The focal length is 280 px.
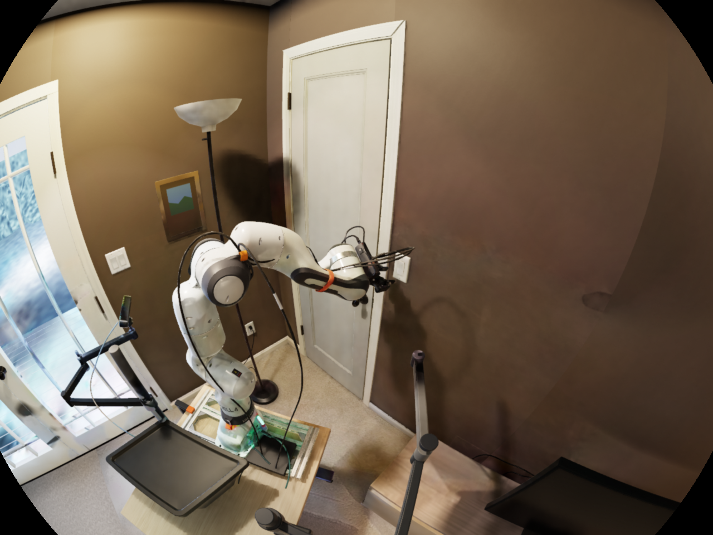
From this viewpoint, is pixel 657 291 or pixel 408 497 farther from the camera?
pixel 657 291

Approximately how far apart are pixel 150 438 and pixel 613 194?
156.9 cm

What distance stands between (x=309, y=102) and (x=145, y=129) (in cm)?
80.0

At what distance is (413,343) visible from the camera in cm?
122.5

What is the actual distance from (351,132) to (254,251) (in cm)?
72.0

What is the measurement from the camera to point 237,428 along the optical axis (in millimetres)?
764

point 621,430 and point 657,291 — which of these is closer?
point 657,291

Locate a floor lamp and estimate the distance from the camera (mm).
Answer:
(205, 110), 777 mm

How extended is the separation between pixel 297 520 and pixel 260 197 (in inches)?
63.64

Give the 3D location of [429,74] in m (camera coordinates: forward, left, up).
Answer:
(0.720, -0.236, 0.621)

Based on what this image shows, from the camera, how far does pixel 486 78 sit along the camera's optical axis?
612mm

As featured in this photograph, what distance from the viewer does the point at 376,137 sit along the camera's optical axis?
3.164 ft

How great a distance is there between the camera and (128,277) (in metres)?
1.089

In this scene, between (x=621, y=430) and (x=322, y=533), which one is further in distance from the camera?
(x=322, y=533)

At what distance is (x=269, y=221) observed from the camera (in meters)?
1.685

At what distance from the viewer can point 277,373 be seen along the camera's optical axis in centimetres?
194.5

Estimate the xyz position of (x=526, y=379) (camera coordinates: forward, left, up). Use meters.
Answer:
(0.866, -0.654, -0.433)

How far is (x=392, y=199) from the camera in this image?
1012mm
